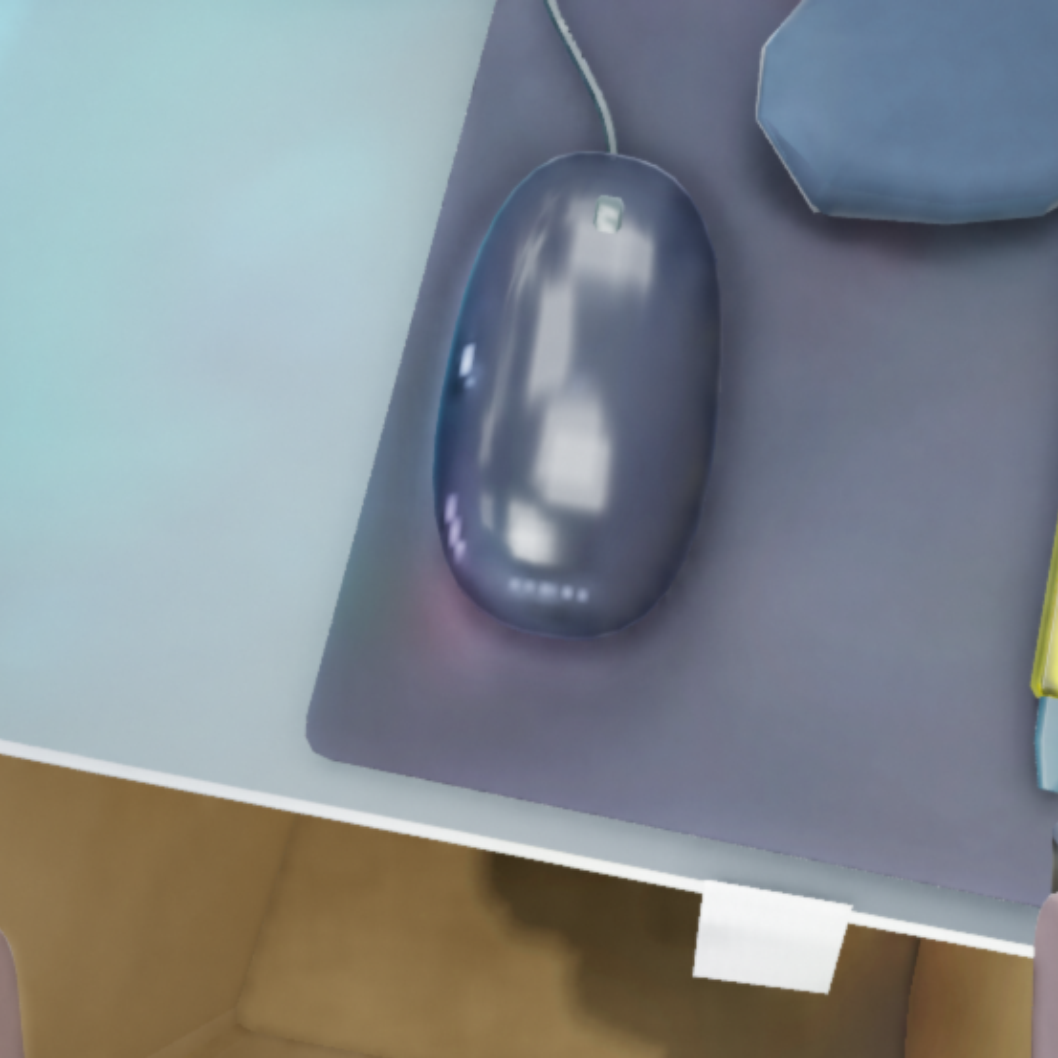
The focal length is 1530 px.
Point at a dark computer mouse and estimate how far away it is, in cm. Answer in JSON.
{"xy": [592, 490], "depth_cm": 30.4}
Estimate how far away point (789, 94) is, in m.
0.326
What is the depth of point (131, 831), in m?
0.636
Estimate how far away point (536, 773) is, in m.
0.330
